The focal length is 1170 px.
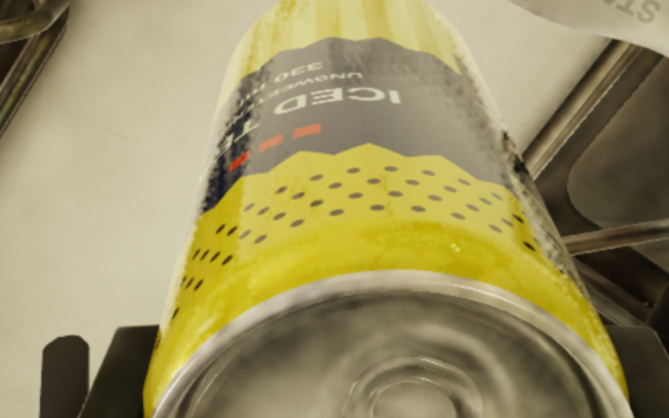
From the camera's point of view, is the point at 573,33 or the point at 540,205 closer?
the point at 540,205

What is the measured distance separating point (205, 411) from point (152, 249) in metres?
0.347

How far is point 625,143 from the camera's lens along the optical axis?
47.3cm

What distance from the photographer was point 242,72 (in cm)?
20.9

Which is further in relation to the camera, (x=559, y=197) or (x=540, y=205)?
(x=559, y=197)

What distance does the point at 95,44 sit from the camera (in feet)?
1.417

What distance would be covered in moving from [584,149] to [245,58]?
0.922 ft

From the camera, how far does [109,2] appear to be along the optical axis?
1.399ft

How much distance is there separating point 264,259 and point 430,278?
19 millimetres

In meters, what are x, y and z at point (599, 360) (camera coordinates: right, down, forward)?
(0.026, 0.015, 0.116)

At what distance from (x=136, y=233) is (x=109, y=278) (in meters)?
0.023

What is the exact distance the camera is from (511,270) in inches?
4.71

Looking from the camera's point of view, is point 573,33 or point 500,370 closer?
point 500,370

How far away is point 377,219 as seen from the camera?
0.401 feet

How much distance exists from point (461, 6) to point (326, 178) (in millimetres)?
304

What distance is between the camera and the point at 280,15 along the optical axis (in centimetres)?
22.8

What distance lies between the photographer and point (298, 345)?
0.119m

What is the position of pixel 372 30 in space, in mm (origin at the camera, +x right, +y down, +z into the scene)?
(6, -30, 200)

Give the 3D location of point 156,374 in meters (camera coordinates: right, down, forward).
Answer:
(-0.019, 0.018, 0.125)

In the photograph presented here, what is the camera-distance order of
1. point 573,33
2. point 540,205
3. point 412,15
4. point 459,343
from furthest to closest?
point 573,33 → point 412,15 → point 540,205 → point 459,343

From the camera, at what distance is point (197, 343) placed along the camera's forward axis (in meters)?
0.120

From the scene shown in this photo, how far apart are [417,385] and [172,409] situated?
2.5 centimetres

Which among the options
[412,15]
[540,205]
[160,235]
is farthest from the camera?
[160,235]
